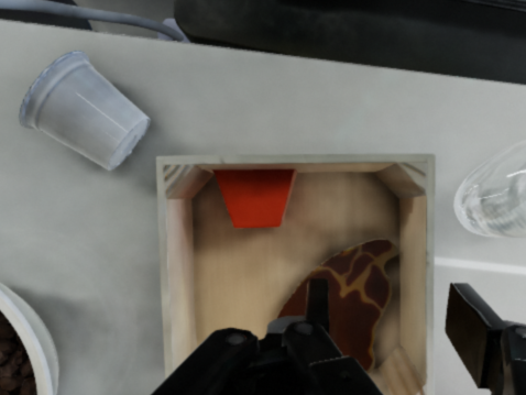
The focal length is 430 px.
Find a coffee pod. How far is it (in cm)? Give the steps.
Pixel: (95, 123)
Edge pixels: (58, 140), (113, 85)
Apparent size = sqrt((113 - 58)^2 + (140 - 85)^2) = 78 px
True size: about 4.1 cm
Distance from the camera = focal length * true size / apparent size = 430 * 4.1 / 78 = 22.6 cm
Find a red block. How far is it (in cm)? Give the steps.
Pixel: (270, 189)
Edge pixels: (254, 169), (254, 227)
Apparent size = 227 - 169 = 58 px
True size: about 3.0 cm
Distance from the camera = focal length * true size / apparent size = 430 * 3.0 / 58 = 22.2 cm
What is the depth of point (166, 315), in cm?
20.3
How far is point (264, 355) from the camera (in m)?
0.11
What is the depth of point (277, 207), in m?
0.22
